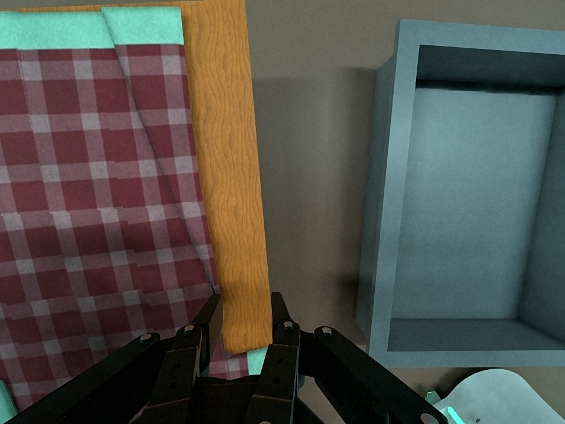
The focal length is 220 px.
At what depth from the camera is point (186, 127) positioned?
18.0 centimetres

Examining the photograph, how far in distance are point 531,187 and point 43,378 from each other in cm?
62.7

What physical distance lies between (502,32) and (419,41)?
86mm

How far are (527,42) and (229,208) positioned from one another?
345 millimetres

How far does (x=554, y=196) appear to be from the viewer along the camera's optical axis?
0.315 metres

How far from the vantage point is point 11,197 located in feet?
0.576

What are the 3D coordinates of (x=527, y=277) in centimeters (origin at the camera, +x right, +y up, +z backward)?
(36.2, -9.6, -34.3)

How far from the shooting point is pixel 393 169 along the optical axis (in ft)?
0.779

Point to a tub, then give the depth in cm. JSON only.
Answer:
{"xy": [492, 232], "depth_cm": 33.1}

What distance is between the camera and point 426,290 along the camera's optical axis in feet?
1.091

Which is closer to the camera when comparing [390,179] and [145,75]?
[145,75]

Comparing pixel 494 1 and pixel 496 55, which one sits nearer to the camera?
pixel 496 55

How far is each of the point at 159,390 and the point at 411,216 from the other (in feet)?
1.097

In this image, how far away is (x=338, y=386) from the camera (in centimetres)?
10.0

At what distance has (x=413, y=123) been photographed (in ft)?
0.984

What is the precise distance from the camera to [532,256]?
1.103ft

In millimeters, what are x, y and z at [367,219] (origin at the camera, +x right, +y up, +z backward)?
(115, -10, -303)

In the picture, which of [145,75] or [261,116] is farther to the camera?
[261,116]
